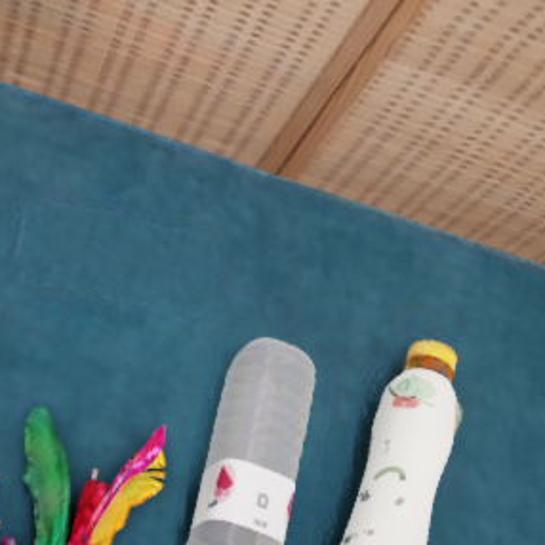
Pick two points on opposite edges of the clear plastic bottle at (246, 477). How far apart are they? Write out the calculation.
Physical span ≈ 6.5 cm
Edges: (206, 468), (295, 489)
Span in pixels = sqrt((295 - 206)^2 + (489 - 468)^2) = 91 px
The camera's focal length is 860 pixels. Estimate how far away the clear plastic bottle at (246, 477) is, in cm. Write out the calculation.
Depth = focal length * physical span / span in pixels = 860 * 6.5 / 91 = 61.4 cm
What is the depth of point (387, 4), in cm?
92.0
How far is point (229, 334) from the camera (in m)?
0.722
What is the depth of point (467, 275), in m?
0.841
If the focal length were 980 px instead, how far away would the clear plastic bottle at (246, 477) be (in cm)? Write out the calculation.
Depth = focal length * physical span / span in pixels = 980 * 6.5 / 91 = 70.0 cm
